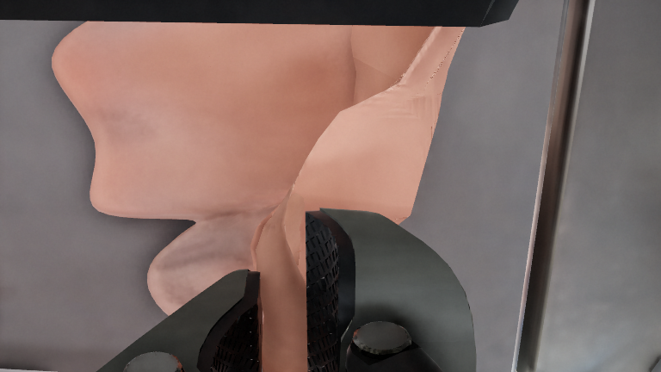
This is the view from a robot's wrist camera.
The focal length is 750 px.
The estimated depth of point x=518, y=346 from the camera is 27.8 cm.
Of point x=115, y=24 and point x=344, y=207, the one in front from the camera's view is point x=344, y=207.
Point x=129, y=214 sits 22.6 cm from the camera.
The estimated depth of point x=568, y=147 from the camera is 24.8 cm.
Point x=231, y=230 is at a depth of 23.2 cm.
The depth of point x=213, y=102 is 21.5 cm.
